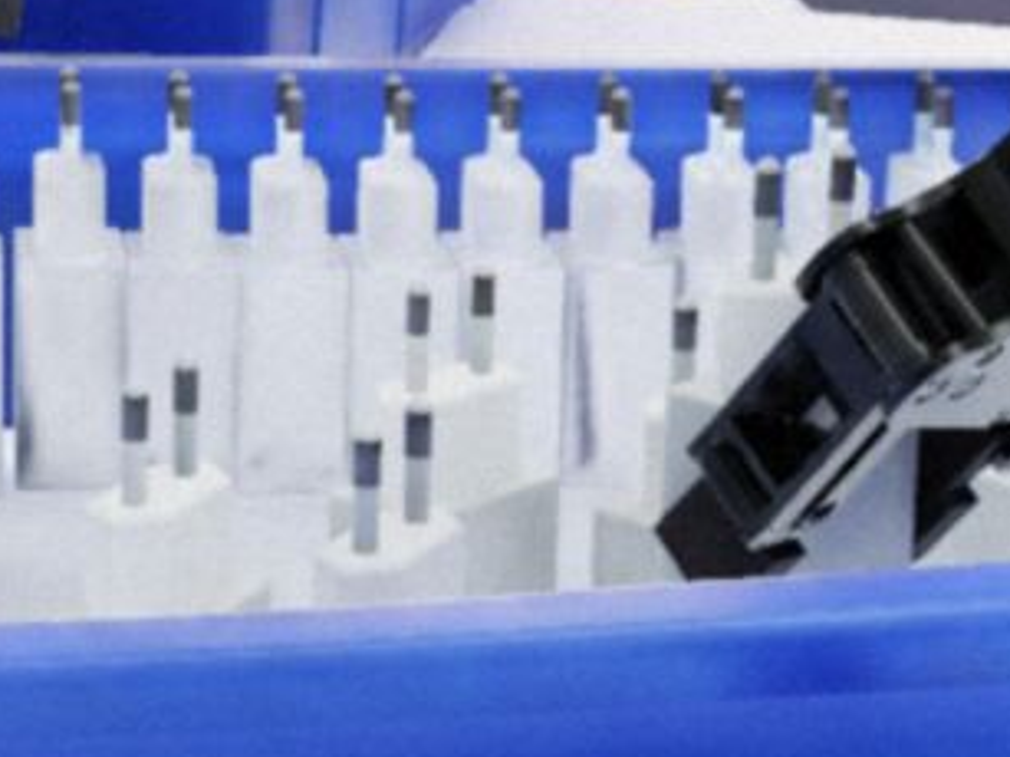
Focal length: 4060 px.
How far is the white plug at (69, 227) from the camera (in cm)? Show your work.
Real span ≈ 8.9 cm
Opposite edges: (69, 66), (69, 489)
Span in the image = 489 - 66 = 423 px
Distance = focal length × real span / span in the image = 4060 × 8.9 / 423 = 85.4 cm
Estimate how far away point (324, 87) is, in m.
0.88
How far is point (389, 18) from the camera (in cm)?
136.9
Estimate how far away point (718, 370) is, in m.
0.62
